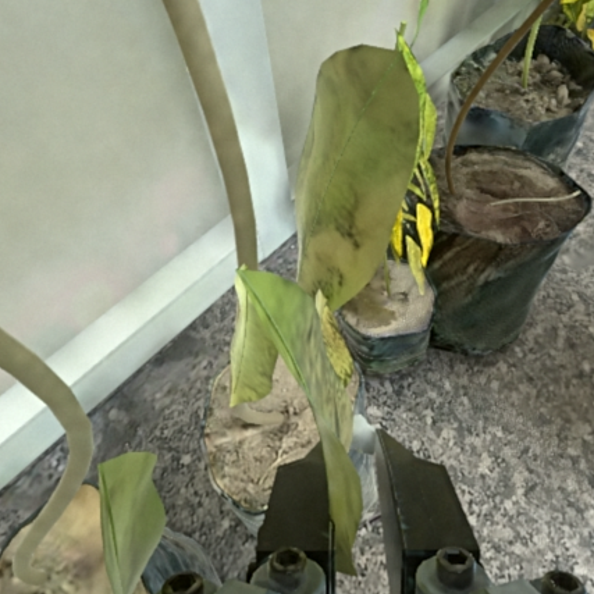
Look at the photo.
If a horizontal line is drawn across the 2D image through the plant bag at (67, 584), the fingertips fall above it.
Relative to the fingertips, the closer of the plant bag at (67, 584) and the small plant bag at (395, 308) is the plant bag.
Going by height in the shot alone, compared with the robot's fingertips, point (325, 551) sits lower.
